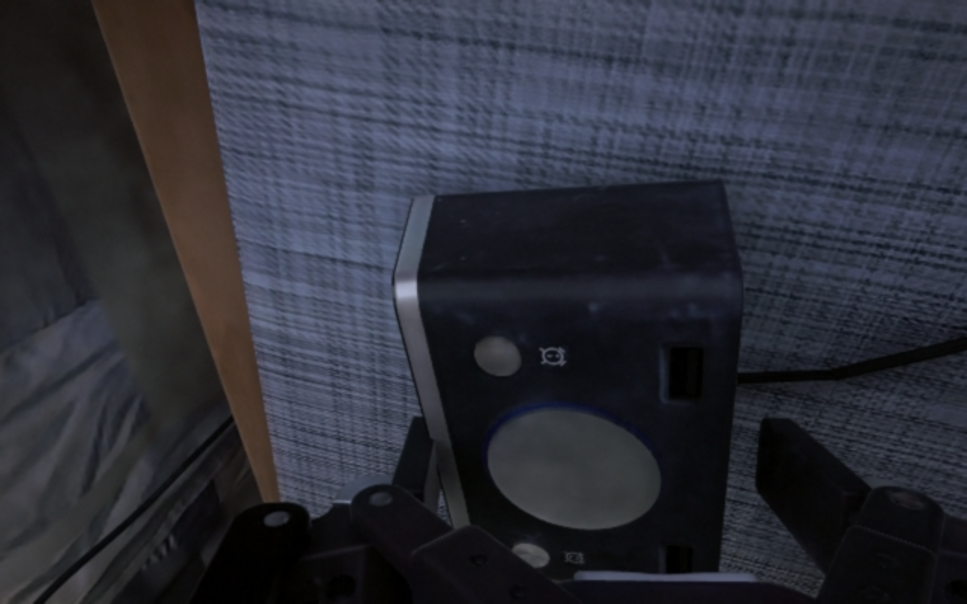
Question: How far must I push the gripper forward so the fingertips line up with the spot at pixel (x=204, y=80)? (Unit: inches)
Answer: 1.2 in

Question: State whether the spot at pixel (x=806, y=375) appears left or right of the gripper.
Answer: right

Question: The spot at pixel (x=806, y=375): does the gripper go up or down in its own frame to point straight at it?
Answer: up

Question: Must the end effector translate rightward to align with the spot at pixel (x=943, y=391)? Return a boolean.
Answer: true

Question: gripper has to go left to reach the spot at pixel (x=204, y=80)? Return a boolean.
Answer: true

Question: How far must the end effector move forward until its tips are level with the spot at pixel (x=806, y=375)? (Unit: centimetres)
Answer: 0.7 cm

